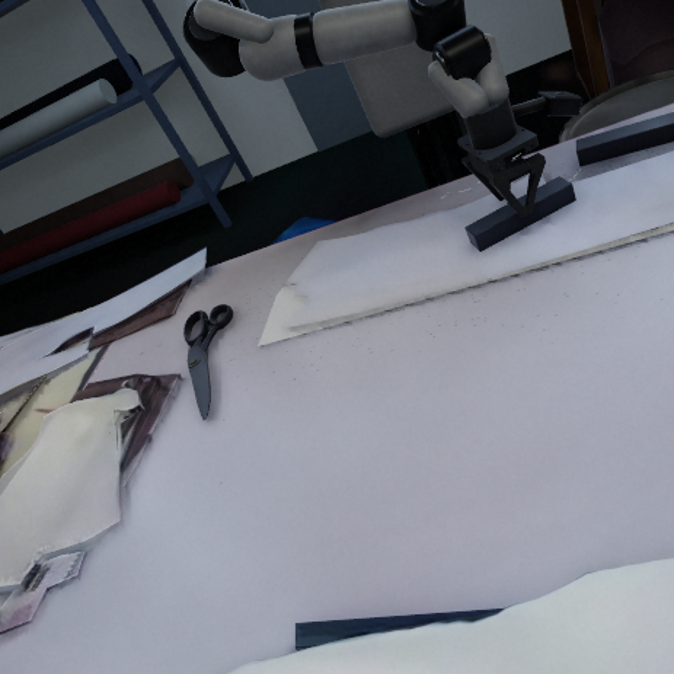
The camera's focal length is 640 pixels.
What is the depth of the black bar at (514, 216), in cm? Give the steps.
Physical size ≈ 14.9 cm
Edge pixels: (470, 240), (573, 185)
Apparent size = √((573 - 470)² + (240 - 185)²) = 117 px
Depth = focal length × physical size / apparent size = 640 × 14.9 / 117 = 81.5 cm
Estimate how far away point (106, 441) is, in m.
0.847
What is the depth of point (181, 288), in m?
1.190
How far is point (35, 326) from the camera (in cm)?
138.2
